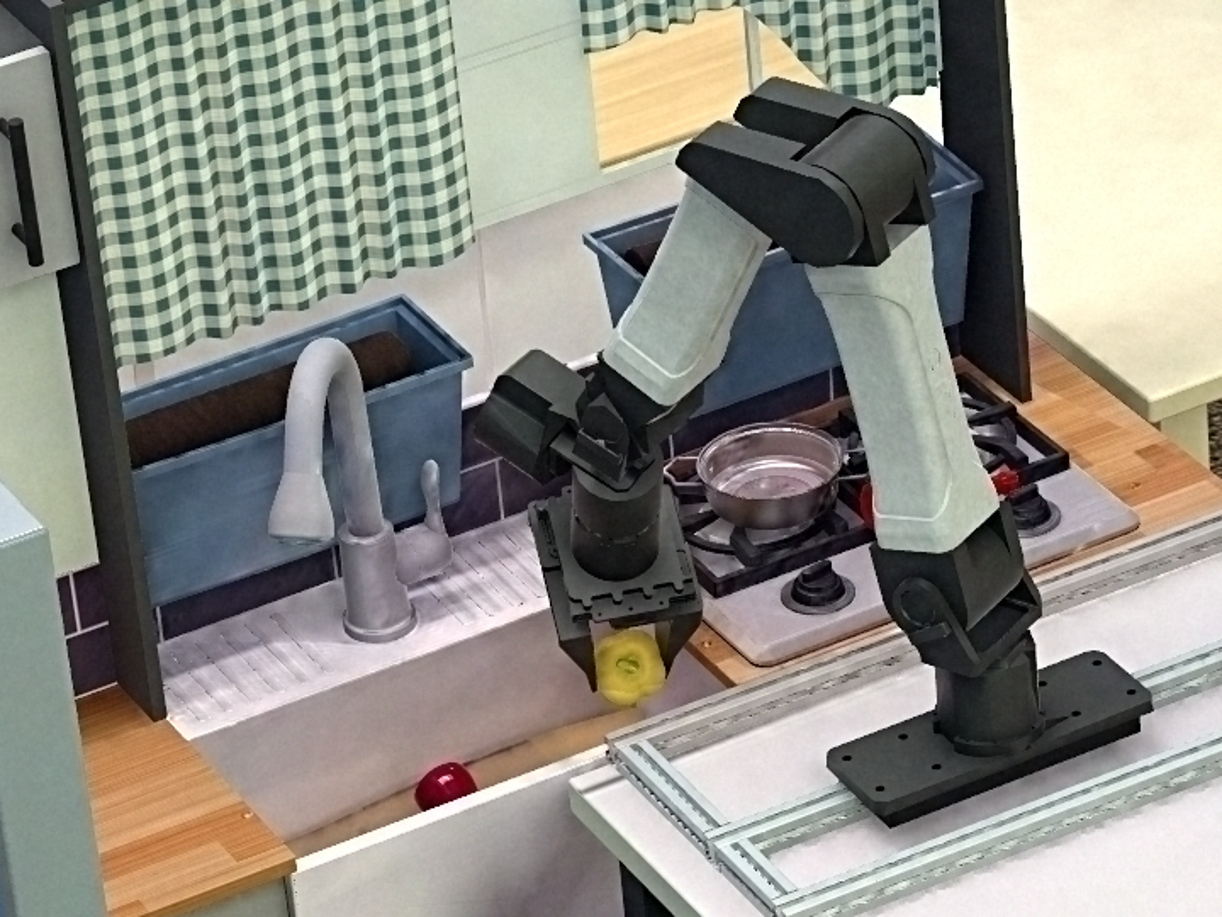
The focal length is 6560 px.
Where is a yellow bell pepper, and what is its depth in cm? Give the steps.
Location: (625, 652)
Edge pixels: (617, 633), (639, 699)
Size in pixels = √((639 - 617)² + (699 - 633)²) = 70 px
Real size ≈ 4.5 cm
Distance from the camera = focal length · real size / size in pixels = 6560 · 4.5 / 70 = 421.7 cm
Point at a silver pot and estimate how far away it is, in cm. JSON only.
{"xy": [800, 462], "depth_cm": 438.5}
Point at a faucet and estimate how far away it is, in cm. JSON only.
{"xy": [297, 513], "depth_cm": 414.0}
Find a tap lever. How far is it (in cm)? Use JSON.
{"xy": [421, 537], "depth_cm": 431.3}
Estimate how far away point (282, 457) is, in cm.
426.8
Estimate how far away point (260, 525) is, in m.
4.293
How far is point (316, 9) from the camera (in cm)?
416.2
